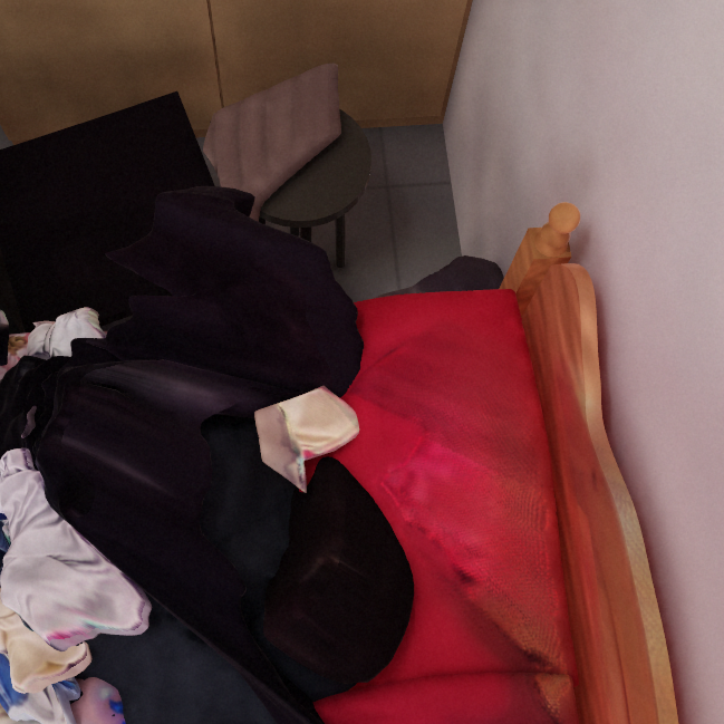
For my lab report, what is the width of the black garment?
19 centimetres.
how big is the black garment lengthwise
26 centimetres.
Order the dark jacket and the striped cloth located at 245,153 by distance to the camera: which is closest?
The dark jacket.
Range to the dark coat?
127 centimetres.
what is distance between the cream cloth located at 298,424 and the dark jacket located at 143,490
27 centimetres.
